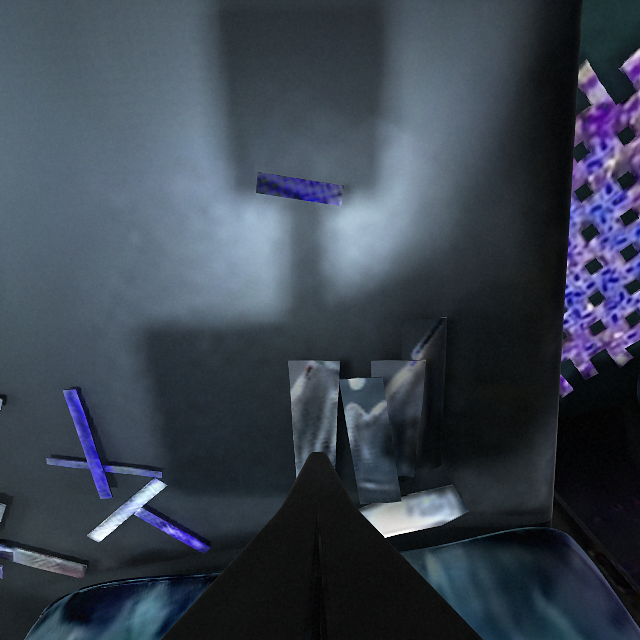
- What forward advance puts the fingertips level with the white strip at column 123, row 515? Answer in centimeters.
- 2 centimeters
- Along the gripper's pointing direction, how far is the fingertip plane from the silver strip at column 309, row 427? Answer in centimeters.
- 2 centimeters
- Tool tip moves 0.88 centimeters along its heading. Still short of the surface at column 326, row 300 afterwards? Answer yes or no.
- yes
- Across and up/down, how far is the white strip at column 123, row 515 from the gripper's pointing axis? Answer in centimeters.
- left 7 centimeters and down 4 centimeters
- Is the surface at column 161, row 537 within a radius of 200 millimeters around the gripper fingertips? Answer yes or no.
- yes
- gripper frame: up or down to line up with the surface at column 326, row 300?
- up
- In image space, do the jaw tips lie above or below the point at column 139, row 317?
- below
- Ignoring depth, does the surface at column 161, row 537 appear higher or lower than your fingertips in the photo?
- lower
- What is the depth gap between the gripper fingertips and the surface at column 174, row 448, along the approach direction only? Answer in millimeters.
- 21 millimeters
